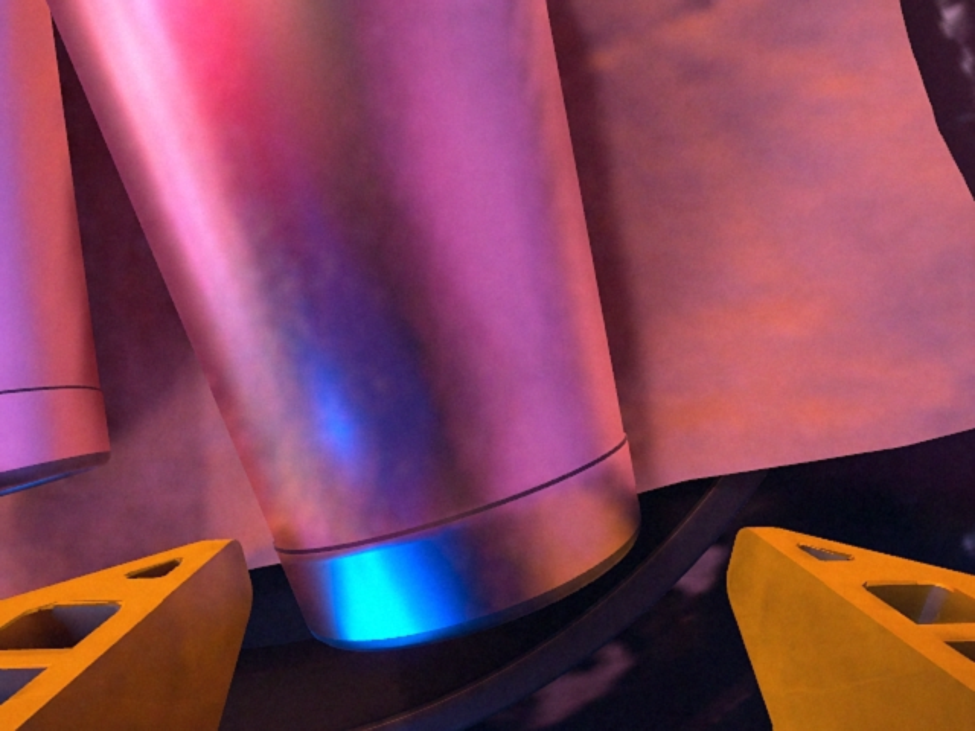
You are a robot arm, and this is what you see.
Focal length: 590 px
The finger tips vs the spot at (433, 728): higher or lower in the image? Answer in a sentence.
In the image, the finger tips appear higher than the spot at (433, 728).

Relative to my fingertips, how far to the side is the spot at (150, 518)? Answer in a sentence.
Lining my fingers up with the spot at (150, 518) takes a sideways move of 7.9 centimeters to the left.

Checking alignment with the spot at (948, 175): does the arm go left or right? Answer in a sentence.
With the gripper as reference, the spot at (948, 175) sits to the right.

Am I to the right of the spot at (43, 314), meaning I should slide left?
yes

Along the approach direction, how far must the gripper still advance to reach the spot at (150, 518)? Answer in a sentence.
Looking down the gripper's axis, the fingertips are behind the spot at (150, 518) by 3.8 centimeters.

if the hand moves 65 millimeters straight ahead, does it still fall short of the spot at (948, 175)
no

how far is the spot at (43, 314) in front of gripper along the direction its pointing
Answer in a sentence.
Projected onto the approach axis, the distance from the fingertips to the spot at (43, 314) comes to 3.1 centimeters.

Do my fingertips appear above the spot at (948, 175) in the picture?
No.

